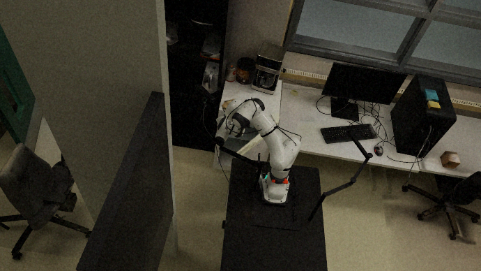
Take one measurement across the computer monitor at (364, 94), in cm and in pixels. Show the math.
Physical span ~ 60.3 cm
Opposite edges: (323, 88), (393, 99)
Span in pixels = sqrt((393 - 323)**2 + (99 - 88)**2) = 71 px
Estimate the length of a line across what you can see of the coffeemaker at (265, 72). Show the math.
Physical span ~ 40.4 cm
Opposite edges: (260, 92), (274, 44)
Span in pixels = sqrt((274 - 260)**2 + (92 - 44)**2) = 50 px
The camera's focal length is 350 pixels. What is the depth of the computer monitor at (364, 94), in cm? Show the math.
Depth = focal length * physical span / span in pixels = 350 * 60.3 / 71 = 297.3 cm
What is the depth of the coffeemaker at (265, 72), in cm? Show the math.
Depth = focal length * physical span / span in pixels = 350 * 40.4 / 50 = 282.8 cm
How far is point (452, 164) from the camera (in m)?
2.83
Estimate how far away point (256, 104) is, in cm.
206.3
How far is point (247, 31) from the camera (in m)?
2.77
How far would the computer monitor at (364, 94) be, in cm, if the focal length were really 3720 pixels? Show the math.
Depth = focal length * physical span / span in pixels = 3720 * 60.3 / 71 = 3159.4 cm
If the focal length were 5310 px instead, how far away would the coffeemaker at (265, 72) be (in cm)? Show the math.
Depth = focal length * physical span / span in pixels = 5310 * 40.4 / 50 = 4290.5 cm
